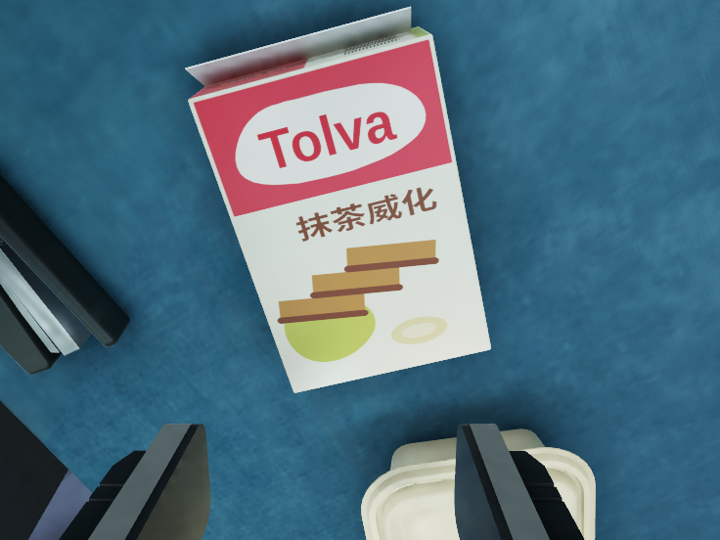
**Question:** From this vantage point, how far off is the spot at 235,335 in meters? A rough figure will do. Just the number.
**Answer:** 0.35

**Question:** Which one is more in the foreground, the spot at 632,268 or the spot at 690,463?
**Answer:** spot at 632,268

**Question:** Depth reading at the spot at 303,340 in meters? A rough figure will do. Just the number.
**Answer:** 0.30

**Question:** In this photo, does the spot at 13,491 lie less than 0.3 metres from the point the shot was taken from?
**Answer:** No.

